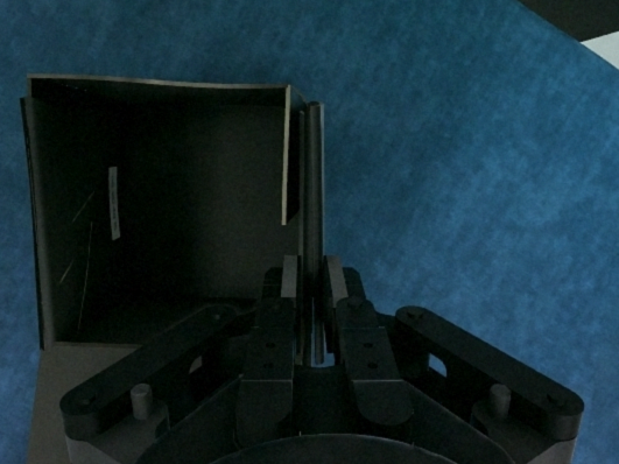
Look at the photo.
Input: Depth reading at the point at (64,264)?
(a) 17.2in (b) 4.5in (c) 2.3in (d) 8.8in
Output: d
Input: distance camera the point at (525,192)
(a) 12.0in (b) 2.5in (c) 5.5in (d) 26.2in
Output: a
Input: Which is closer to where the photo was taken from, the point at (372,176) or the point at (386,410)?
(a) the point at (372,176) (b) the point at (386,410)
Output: b
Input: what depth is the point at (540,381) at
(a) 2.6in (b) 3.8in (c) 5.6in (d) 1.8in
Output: c
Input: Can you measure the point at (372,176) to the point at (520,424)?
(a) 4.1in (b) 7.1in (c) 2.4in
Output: b
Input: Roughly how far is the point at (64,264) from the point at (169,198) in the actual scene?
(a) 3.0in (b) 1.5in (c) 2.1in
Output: a
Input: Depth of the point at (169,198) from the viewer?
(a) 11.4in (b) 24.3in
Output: a
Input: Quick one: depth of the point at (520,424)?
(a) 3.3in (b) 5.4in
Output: b
